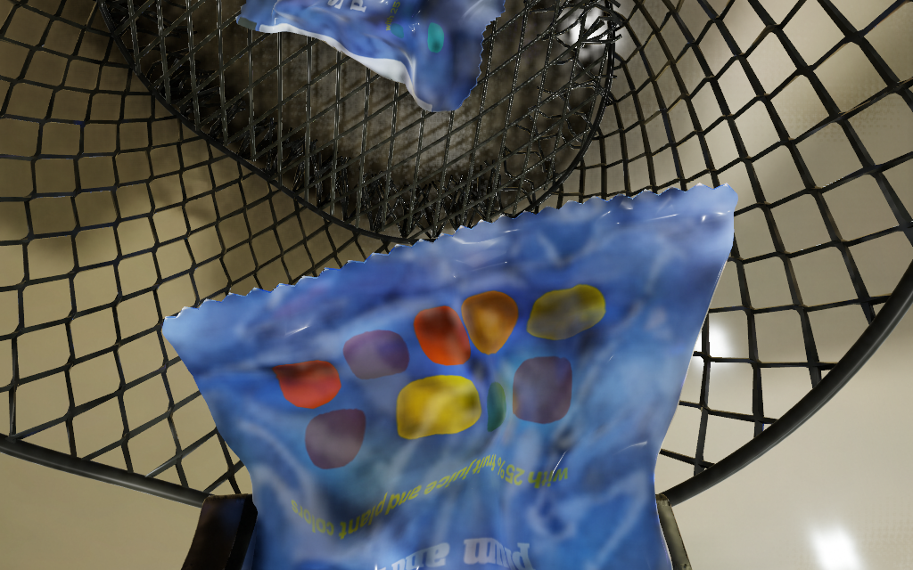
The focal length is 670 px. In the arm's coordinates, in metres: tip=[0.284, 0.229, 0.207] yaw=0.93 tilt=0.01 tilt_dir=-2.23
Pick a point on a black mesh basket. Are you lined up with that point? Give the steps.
Black mesh basket: pixel (846, 365)
Going straight down, the gripper lands at: (454, 163)
Gap right in the image ≈ 0.066 m
Gap up in the image ≈ 0.008 m (measured parallel to the ground, though from here the point appears below the landing spot)
Image right, in the arm's axes = (cos(yaw), sin(yaw)) = (cos(0.93), sin(0.93)) = (0.598, 0.802)
Image up, in the arm's axes = (-sin(yaw), cos(yaw)) = (-0.802, 0.598)
Move = gap right * image right + gap up * image up = 0.066 * (0.598, 0.802) + 0.008 * (-0.802, 0.598) = (0.033, 0.058) m
Target = tip + move = (0.284, 0.229) + (0.033, 0.058) = (0.317, 0.287) m
Length of the move = sqrt(0.033^2 + 0.058^2) = 0.067 m
Lined up (within 0.02 m)? 0.067 >= 0.02, so no
